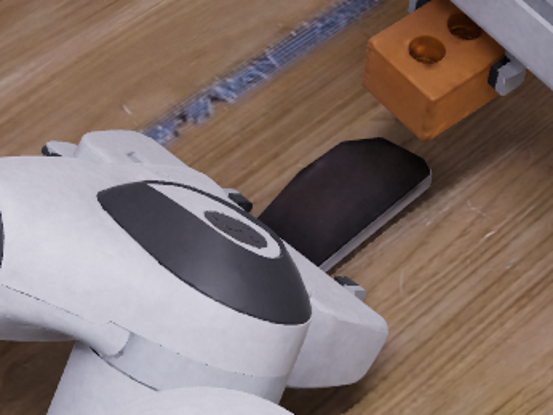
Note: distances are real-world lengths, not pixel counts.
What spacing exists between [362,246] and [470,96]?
0.129 m

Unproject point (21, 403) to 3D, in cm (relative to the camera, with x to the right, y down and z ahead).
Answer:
(-14.0, 10.7, 100.5)

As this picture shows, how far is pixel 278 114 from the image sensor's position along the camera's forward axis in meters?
1.145

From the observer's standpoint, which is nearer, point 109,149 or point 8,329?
point 8,329

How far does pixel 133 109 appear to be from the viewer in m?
1.147

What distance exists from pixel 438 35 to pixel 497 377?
191 millimetres

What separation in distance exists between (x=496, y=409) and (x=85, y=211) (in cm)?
29.9

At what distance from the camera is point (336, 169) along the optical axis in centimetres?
107.9

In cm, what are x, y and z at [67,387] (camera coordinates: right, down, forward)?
(-9.3, 8.0, 81.7)

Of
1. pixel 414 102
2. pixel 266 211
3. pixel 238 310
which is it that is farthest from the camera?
pixel 266 211

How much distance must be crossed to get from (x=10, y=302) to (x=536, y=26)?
304 mm

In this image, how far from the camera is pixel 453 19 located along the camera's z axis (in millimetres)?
1006

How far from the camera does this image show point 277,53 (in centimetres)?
117.9

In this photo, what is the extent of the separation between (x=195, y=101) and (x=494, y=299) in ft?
0.767

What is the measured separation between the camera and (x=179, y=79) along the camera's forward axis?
3.820ft

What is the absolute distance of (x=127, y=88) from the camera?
3.802 ft

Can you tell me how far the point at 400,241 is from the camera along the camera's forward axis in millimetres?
1080

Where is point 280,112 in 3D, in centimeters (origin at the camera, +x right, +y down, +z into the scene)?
(0.2, -5.9, 114.6)

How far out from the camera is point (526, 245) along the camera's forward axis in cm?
107.9

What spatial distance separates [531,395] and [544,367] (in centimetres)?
2.0

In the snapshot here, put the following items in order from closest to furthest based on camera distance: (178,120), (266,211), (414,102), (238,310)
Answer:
(238,310), (414,102), (266,211), (178,120)

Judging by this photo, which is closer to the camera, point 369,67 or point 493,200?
point 369,67

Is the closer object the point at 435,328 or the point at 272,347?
the point at 272,347
